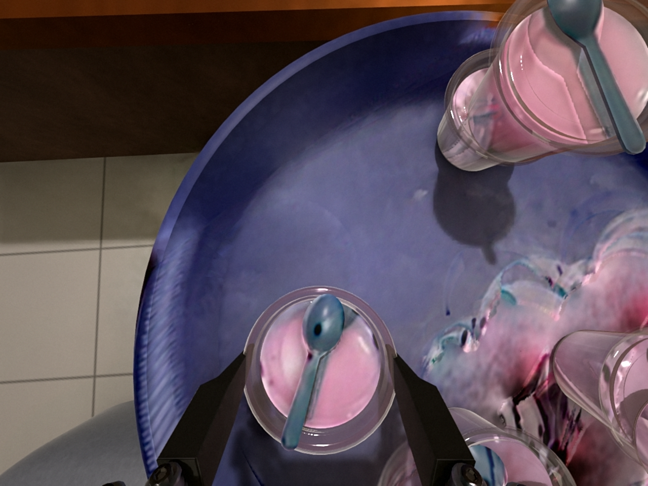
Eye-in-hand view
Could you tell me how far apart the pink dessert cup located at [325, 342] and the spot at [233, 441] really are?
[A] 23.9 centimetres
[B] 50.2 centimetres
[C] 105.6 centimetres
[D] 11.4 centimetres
[D]
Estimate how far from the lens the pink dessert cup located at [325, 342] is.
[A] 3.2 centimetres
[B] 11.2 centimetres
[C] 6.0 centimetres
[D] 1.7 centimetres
[B]
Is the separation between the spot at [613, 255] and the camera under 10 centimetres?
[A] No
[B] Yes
[A]
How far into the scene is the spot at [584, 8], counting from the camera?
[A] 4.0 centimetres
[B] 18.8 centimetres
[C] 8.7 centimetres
[C]
